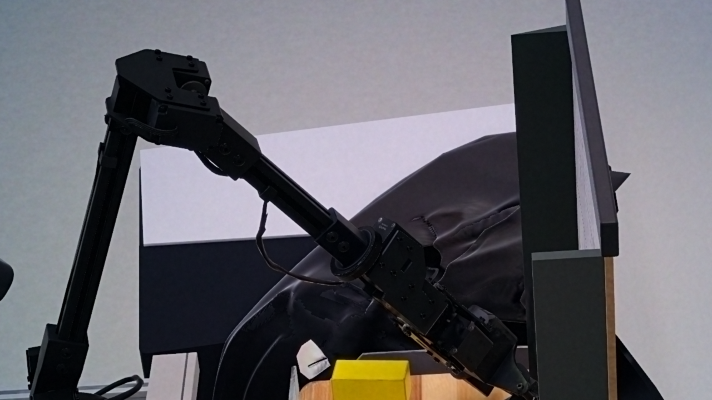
Q1. in the picture how much farther away point (x=181, y=169) is than point (x=407, y=234)
A1. Roughly 0.68 meters

Q2. how about point (x=512, y=178), is it farther than 3 meters from the camera
Reply YES or NO.
A2. NO

Q3. Say whether point (x=633, y=360) is located less than 0.8 meters from the camera that shot this. Reply YES or NO.
A3. NO

Q4. Find the depth of point (x=338, y=168).
A4. Roughly 2.15 meters

